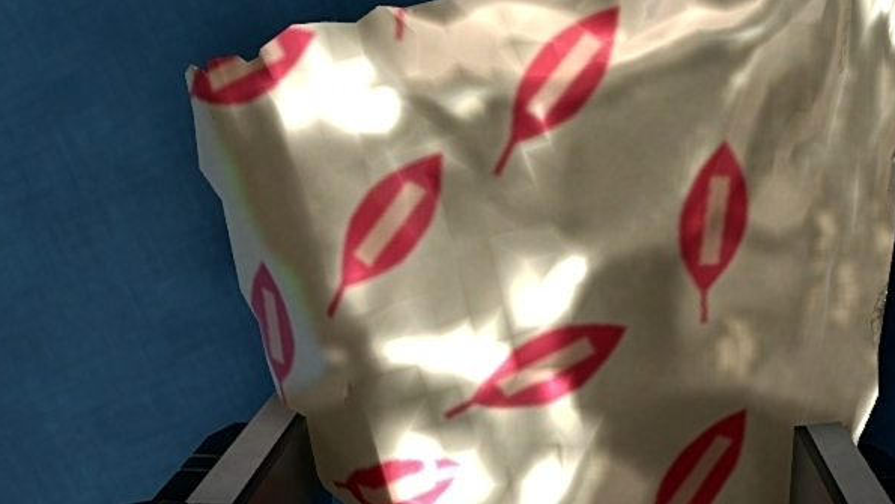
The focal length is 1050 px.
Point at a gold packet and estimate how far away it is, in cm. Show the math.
Location: (593, 408)
Endpoints: (241, 287), (887, 287)
Apparent span = 887 - 241 = 646 px
Real span ~ 8.2 cm
Distance from the camera = focal length * real span / apparent span = 1050 * 8.2 / 646 = 13.3 cm
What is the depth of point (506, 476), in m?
0.123
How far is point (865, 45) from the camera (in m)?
0.129
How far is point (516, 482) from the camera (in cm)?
12.4
